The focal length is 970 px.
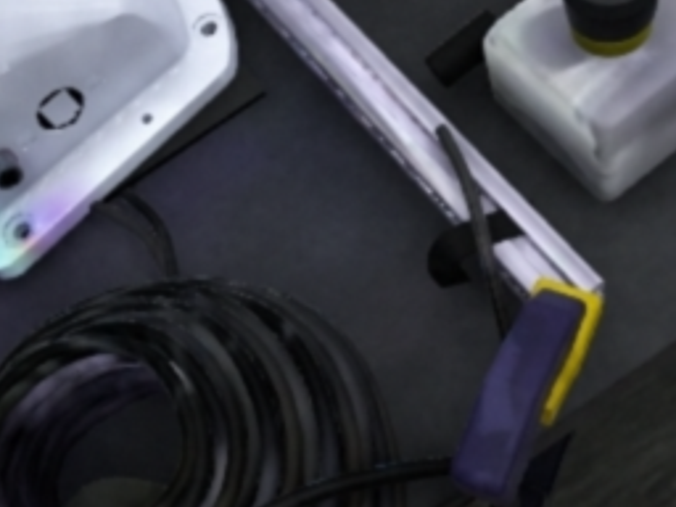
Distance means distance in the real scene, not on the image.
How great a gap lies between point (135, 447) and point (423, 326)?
13.2 cm

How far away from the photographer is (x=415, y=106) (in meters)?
0.424

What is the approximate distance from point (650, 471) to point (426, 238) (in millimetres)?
979

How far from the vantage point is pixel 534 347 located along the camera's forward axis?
326 millimetres

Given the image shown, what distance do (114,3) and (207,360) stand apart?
174mm

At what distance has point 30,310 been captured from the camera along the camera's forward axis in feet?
1.525

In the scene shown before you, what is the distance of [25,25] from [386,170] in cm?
16.7

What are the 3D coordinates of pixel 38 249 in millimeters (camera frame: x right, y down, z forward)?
(-139, -2, 467)

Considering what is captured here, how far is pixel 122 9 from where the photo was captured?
441 millimetres

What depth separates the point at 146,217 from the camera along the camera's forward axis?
45.7 centimetres

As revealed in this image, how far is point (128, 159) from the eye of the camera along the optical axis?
0.471m

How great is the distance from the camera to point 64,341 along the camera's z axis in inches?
14.91

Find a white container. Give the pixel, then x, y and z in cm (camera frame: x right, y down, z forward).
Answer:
[574,72], at (9.4, -7.2, 37.9)

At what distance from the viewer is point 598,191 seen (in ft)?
1.328

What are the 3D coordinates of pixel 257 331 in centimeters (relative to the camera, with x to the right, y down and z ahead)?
(-3.1, 3.0, 38.8)
